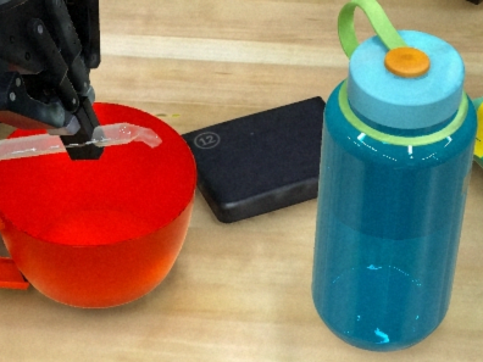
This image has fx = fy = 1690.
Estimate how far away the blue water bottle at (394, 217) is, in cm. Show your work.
True size ~ 8.9 cm
Edges: (317, 211), (462, 224)
Apparent size = sqrt((462 - 317)**2 + (224 - 211)**2) = 146 px
Depth = focal length * true size / apparent size = 1690 * 8.9 / 146 = 103.0 cm
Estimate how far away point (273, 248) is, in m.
1.174
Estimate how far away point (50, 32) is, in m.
0.976
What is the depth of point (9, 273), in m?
1.148
